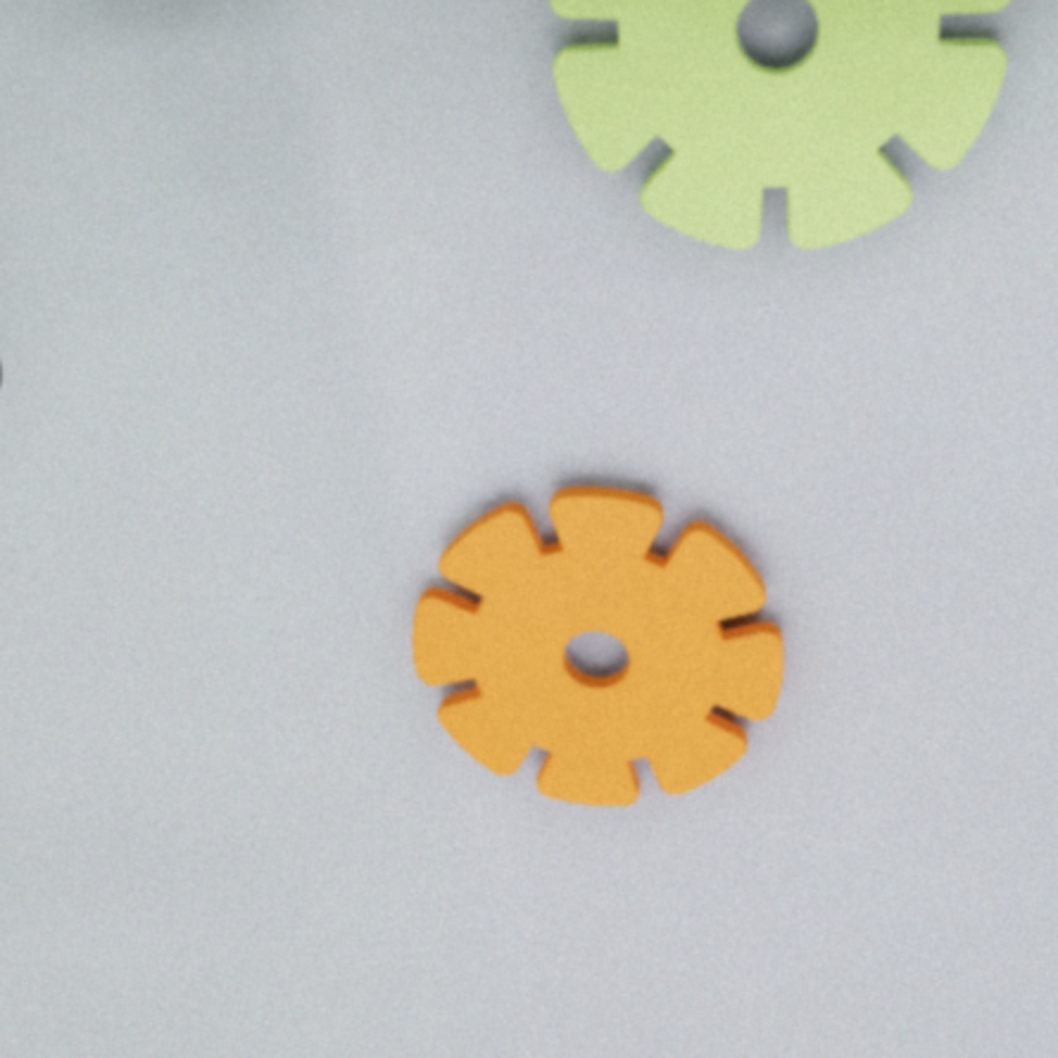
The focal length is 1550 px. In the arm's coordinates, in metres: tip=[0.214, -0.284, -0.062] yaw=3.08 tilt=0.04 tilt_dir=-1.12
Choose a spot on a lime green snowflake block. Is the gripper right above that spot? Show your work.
Lime green snowflake block: pixel (631, 84)
Going straight down, the gripper lands at: (773, 111)
Error right in the picture ≈ -0.010 m
Error up in the picture ≈ 0.002 m
Picture right, in the arm's axes = (cos(yaw), sin(yaw)) = (cos(3.08), sin(3.08)) = (-0.998, 0.062)
Picture up, in the arm's axes = (-sin(yaw), cos(yaw)) = (-0.062, -0.998)
Move = error right × picture right + error up × picture up = -0.010 × (-0.998, 0.062) + 0.002 × (-0.062, -0.998) = (0.010, -0.003) m
Goal = tip + move = (0.214, -0.284) + (0.010, -0.003) = (0.224, -0.287) m
Distance to move = √(0.010² + (-0.003)²) = 0.010 m
Lined up (within 0.02 m)? 0.010 < 0.02, so yes
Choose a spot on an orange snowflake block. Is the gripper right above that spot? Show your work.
Orange snowflake block: pixel (571, 712)
Going straight down, the gripper lands at: (773, 111)
Error right in the picture ≈ -0.016 m
Error up in the picture ≈ -0.054 m
Picture right, in the arm's axes = (cos(yaw), sin(yaw)) = (cos(3.08), sin(3.08)) = (-0.998, 0.062)
Picture up, in the arm's axes = (-sin(yaw), cos(yaw)) = (-0.062, -0.998)
Move = error right × picture right + error up × picture up = -0.016 × (-0.998, 0.062) + (-0.054) × (-0.062, -0.998) = (0.019, 0.053) m
Goal = tip + move = (0.214, -0.284) + (0.019, 0.053) = (0.233, -0.231) m
Distance to move = √(0.019² + 0.053²) = 0.056 m
Lined up (within 0.02 m)? 0.056 ≥ 0.02, so no
